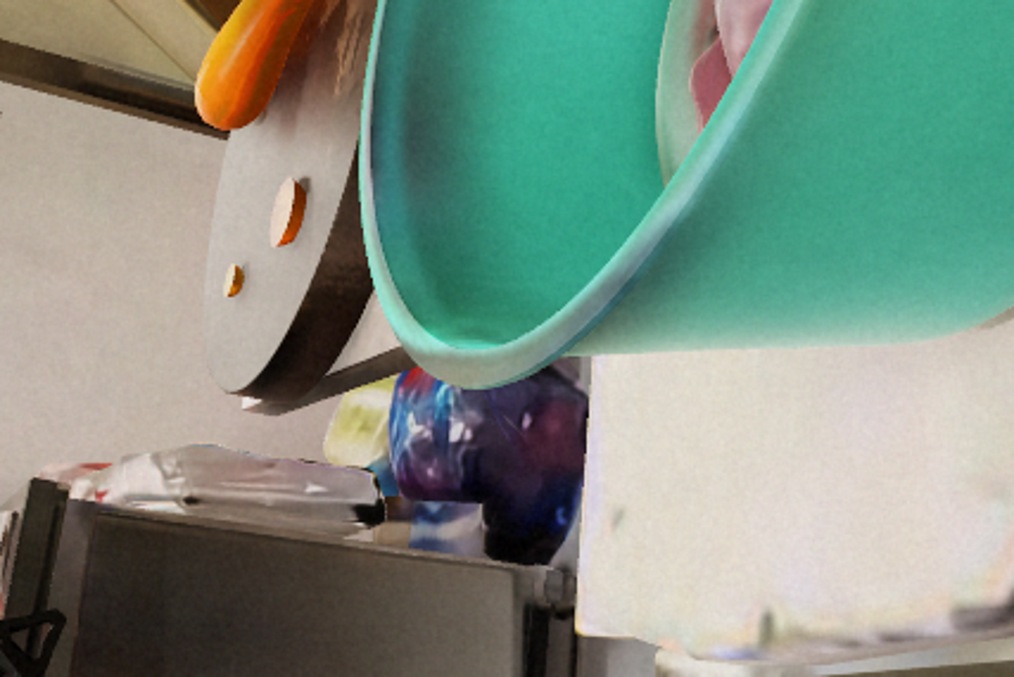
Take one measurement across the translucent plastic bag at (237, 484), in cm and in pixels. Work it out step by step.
Actual size ≈ 34.5 cm
Opposite edges: (109, 466), (384, 506)
Size in the image = √((384 − 109)² + (506 − 466)²) = 278 px
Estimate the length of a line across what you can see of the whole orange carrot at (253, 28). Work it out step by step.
Actual size ≈ 4.4 cm
Opposite edges: (230, 17), (289, 45)
Size in the image = √((289 − 230)² + (45 − 17)²) = 65 px
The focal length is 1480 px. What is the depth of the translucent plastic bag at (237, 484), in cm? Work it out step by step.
Distance from the camera = focal length × actual size / size in the image = 1480 × 34.5 / 278 = 183.7 cm
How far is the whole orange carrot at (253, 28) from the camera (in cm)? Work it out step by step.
Distance from the camera = focal length × actual size / size in the image = 1480 × 4.4 / 65 = 100.2 cm
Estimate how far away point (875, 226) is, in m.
0.250
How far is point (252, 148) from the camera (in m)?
1.087
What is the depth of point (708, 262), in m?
0.244
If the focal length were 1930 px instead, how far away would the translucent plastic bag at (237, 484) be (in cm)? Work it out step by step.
Distance from the camera = focal length × actual size / size in the image = 1930 × 34.5 / 278 = 239.5 cm
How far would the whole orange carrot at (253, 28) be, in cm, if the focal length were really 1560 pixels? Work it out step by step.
Distance from the camera = focal length × actual size / size in the image = 1560 × 4.4 / 65 = 105.6 cm
